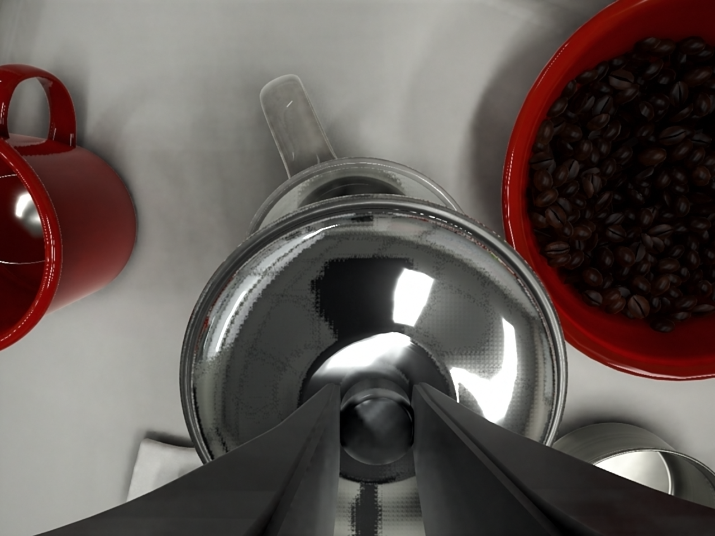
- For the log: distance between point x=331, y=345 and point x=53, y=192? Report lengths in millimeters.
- 141 mm
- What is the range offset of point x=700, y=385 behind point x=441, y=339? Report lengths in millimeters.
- 164 mm
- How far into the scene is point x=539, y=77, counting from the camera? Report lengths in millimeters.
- 189 mm
